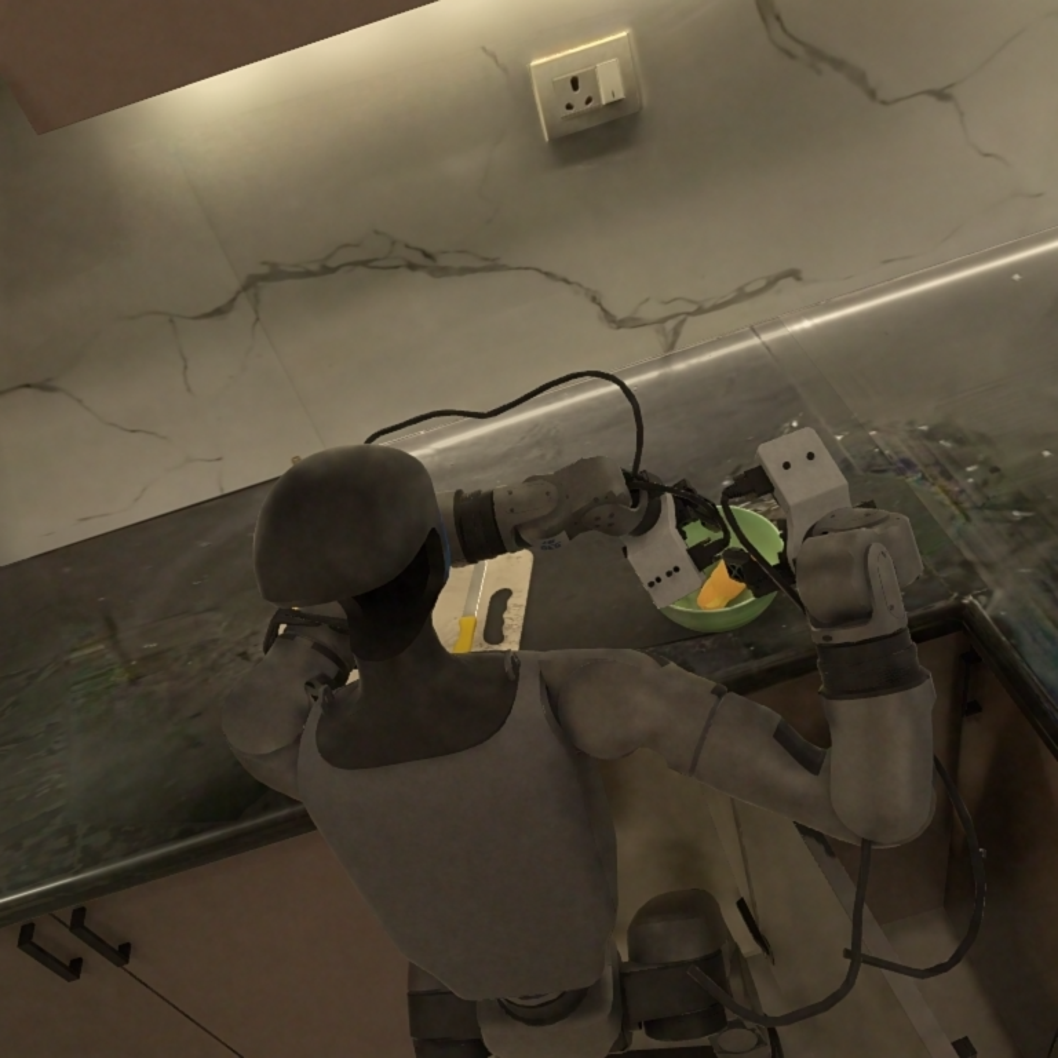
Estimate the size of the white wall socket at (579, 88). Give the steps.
True size ≈ 11.8 cm
Edges: (536, 103), (633, 71)
Size in pixels = √((633 − 536)² + (103 − 71)²) = 102 px
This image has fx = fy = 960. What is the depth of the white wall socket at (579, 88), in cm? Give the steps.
Depth = focal length × true size ÷ size in pixels = 960 × 11.8 ÷ 102 = 111.1 cm
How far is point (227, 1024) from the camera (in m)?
1.290
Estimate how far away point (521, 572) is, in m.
1.123
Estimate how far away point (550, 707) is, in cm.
68.2
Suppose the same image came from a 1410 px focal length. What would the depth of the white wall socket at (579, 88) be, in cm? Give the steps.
Depth = focal length × true size ÷ size in pixels = 1410 × 11.8 ÷ 102 = 163.1 cm
